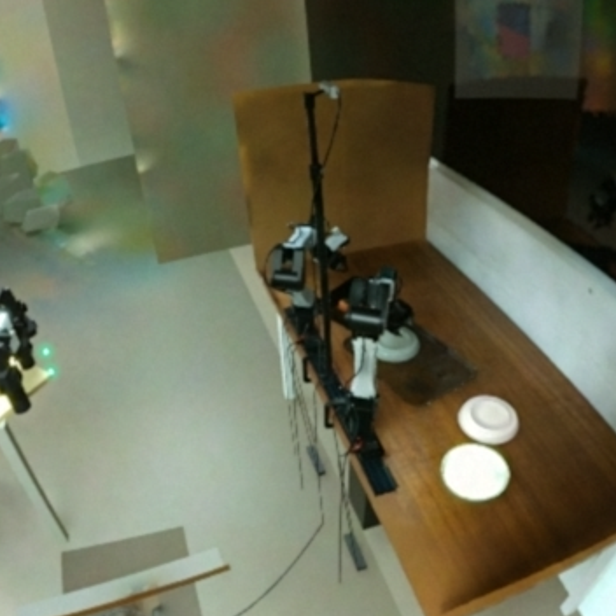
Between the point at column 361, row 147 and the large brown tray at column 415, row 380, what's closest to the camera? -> Should be the large brown tray at column 415, row 380.
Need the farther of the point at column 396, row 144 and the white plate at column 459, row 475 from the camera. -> The farther one is the point at column 396, row 144.
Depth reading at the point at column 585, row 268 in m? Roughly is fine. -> Around 1.5 m.
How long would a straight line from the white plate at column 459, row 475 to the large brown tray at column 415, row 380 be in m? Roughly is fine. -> Roughly 0.4 m in a straight line.
